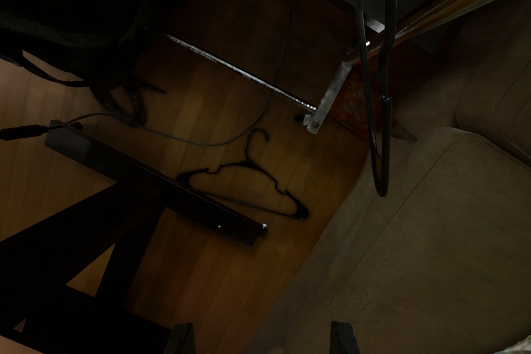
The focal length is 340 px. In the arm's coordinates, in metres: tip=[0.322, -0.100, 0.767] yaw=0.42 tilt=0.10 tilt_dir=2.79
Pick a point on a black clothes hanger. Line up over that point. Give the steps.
Black clothes hanger: pixel (389, 30)
Going straight down, the gripper lands at: (292, 128)
Error right in the image ≈ 0.063 m
Error up in the image ≈ 0.129 m
Image right, in the arm's axes = (cos(yaw), sin(yaw)) = (cos(0.42), sin(0.42)) = (0.913, 0.408)
Image up, in the arm's axes = (-sin(yaw), cos(yaw)) = (-0.408, 0.913)
Move = error right × image right + error up × image up = 0.063 × (0.913, 0.408) + 0.129 × (-0.408, 0.913) = (0.005, 0.143) m
New position = tip + move = (0.322, -0.100) + (0.005, 0.143) = (0.327, 0.043) m
Length of the move = √(0.005² + 0.143²) = 0.143 m
Lined up already (within 0.02 m)? 0.143 ≥ 0.02, so no
